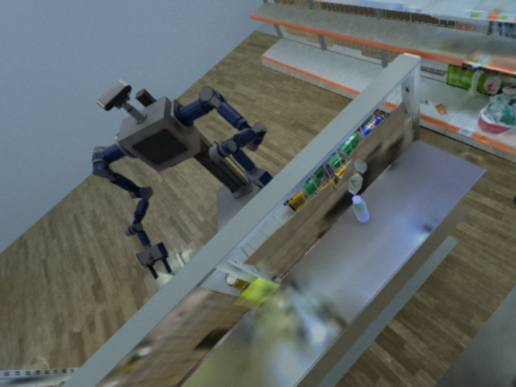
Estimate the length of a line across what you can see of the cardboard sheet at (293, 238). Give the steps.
Actual size ≈ 38.8 cm
Edges: (264, 268), (336, 196)
Size in the image = √((336 - 264)² + (268 - 196)²) = 102 px
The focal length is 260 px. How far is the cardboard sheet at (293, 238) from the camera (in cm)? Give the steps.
Distance = focal length · actual size / size in the image = 260 · 38.8 / 102 = 98.9 cm
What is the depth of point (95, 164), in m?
1.380
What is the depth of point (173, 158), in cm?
143.0
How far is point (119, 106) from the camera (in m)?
1.202
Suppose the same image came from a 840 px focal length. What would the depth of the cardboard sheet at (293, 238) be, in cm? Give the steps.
Distance = focal length · actual size / size in the image = 840 · 38.8 / 102 = 319.5 cm
